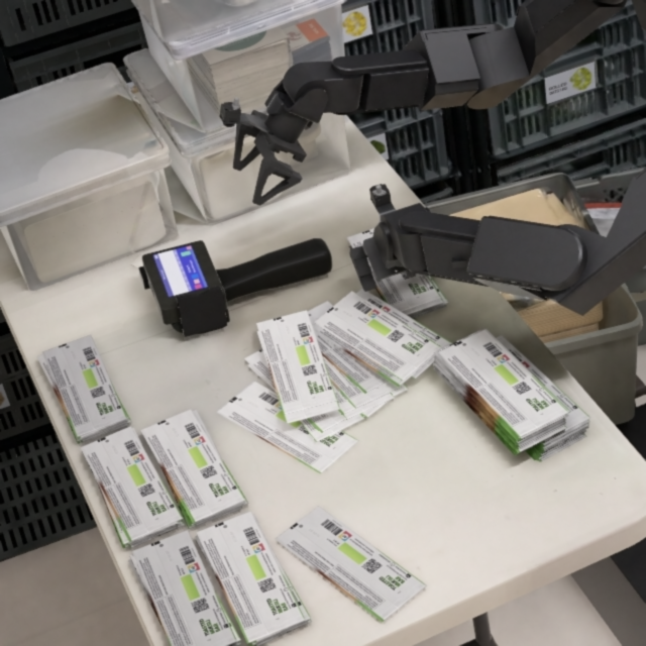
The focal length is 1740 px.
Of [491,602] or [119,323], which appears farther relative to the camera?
[119,323]

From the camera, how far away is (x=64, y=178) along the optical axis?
8.879 ft

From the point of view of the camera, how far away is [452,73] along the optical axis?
2.640m

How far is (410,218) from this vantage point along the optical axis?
2.408 m

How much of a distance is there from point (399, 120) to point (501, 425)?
4.227 feet

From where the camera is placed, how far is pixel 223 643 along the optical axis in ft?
7.085

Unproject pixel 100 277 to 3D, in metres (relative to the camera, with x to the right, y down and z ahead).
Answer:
(-0.356, -0.073, 2.786)

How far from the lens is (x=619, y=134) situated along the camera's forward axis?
12.165 ft

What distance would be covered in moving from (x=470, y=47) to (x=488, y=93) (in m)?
0.076

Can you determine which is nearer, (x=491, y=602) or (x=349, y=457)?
(x=491, y=602)

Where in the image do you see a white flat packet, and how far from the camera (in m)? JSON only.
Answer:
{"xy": [364, 579], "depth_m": 2.219}

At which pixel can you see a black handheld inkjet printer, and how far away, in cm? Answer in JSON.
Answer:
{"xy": [192, 268], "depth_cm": 265.2}

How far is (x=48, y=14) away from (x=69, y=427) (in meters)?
0.915

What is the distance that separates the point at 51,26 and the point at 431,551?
4.428 feet

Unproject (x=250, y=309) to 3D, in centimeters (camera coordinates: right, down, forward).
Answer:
(-11.0, -2.1, 266.8)

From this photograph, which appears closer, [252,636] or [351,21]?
[252,636]

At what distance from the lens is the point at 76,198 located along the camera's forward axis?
269.8cm

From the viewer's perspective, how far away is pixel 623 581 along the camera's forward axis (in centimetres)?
286.7

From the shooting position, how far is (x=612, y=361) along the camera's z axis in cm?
294.6
